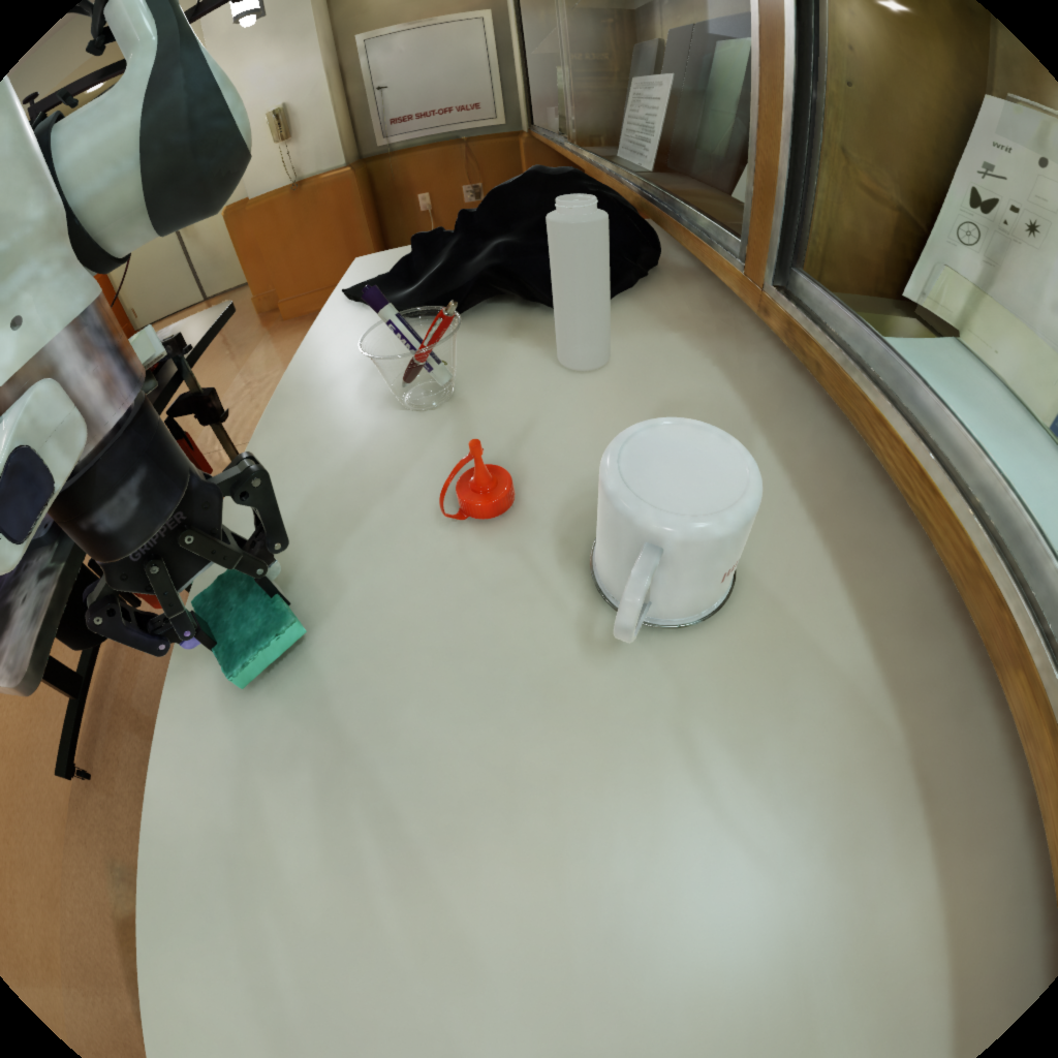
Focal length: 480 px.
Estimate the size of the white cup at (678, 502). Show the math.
Physical size ≈ 12.3 cm
Opposite edges: (665, 629), (687, 418)
Size in pixels = √((687 − 665)² + (629 − 418)²) = 212 px
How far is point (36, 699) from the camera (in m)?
1.033
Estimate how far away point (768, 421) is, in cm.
38.0
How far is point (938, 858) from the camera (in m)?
0.152
